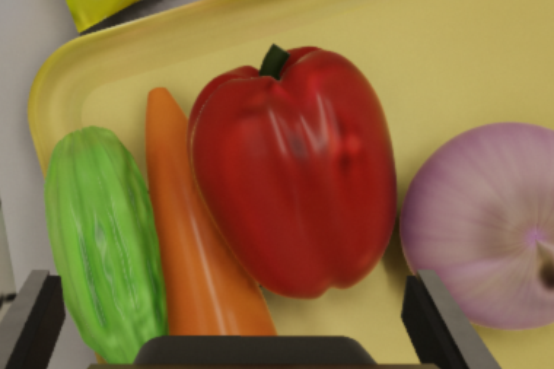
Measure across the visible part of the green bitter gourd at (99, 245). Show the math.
True span ≈ 4.5 cm
Edge pixels: (52, 254), (157, 235)
Span in pixels = √((157 − 52)² + (254 − 235)²) = 107 px
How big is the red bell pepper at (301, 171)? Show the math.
True span ≈ 9.6 cm
Edge pixels: (248, 65), (357, 284)
Span in pixels = √((357 − 248)² + (284 − 65)²) = 245 px
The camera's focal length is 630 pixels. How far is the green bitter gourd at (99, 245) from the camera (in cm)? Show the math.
Distance = focal length × true span ÷ span in pixels = 630 × 4.5 ÷ 107 = 26.5 cm
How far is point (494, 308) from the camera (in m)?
0.234
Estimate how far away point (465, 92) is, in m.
0.293
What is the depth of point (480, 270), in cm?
22.8
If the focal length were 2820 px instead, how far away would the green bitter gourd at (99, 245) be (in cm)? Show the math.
Distance = focal length × true span ÷ span in pixels = 2820 × 4.5 ÷ 107 = 118.6 cm
